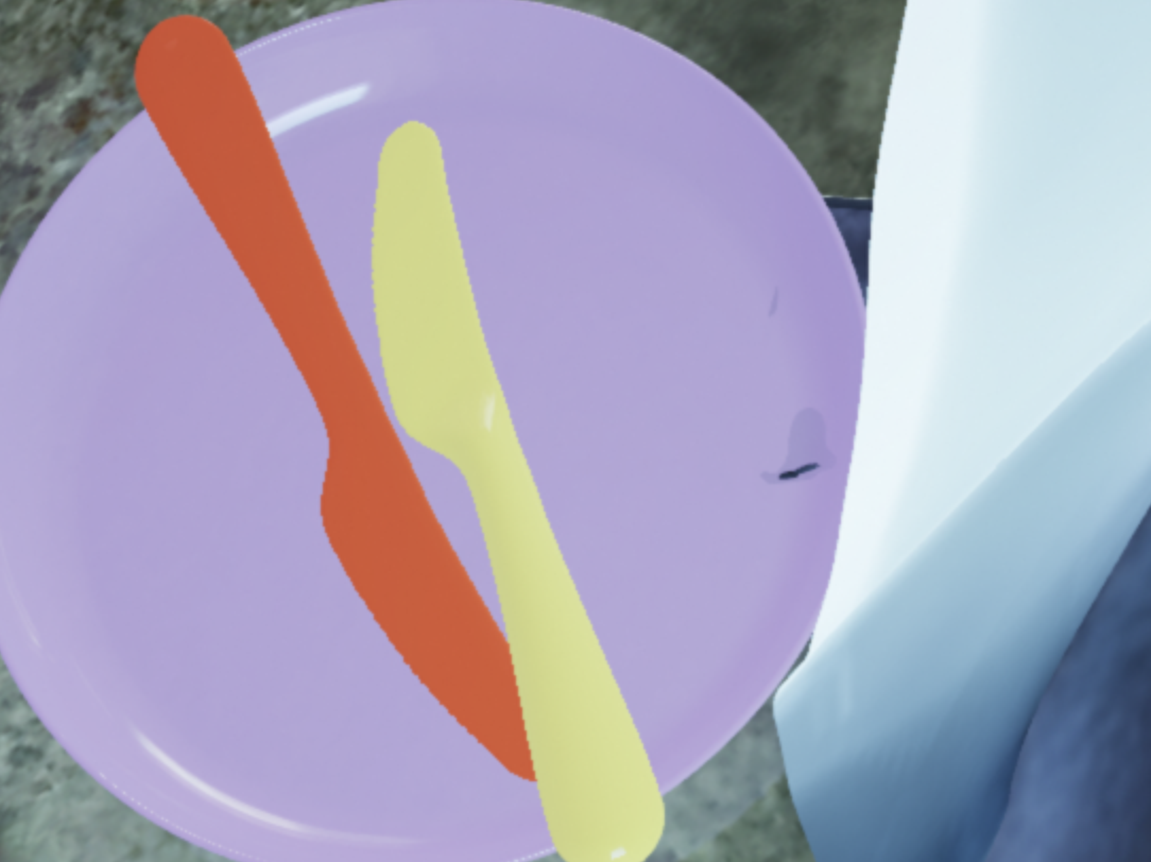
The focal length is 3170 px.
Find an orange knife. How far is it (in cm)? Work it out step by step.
Pixel: (376, 485)
Edges: (156, 25), (495, 757)
Size in the image = √((495 − 156)² + (757 − 25)²) = 807 px
Physical size ≈ 16.6 cm
Depth = focal length × physical size / size in the image = 3170 × 16.6 / 807 = 65.2 cm
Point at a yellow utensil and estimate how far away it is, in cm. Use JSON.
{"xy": [447, 381], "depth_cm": 63.6}
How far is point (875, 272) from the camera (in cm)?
16.5
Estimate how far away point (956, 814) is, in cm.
58.2
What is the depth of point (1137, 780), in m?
0.559
